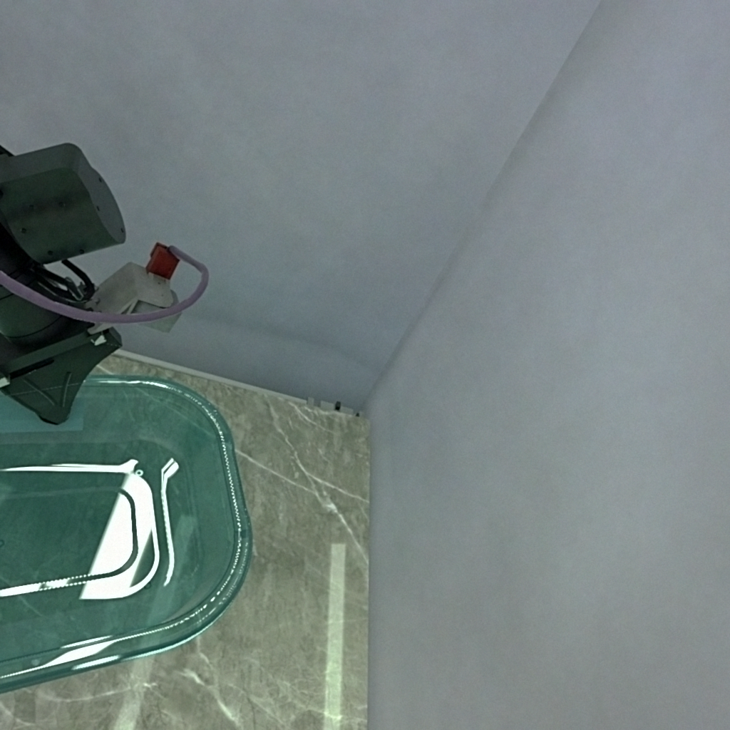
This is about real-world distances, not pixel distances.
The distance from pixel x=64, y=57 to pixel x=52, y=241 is 216 millimetres.
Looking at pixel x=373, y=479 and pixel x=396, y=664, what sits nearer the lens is pixel x=396, y=664.
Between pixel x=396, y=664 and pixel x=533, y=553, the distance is 205 millimetres.
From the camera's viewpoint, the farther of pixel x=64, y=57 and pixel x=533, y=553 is pixel x=64, y=57.
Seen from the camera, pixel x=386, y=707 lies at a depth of 419 millimetres.
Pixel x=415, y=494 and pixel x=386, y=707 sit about 180 millimetres from each other.
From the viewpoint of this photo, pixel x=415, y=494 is 485 millimetres away.
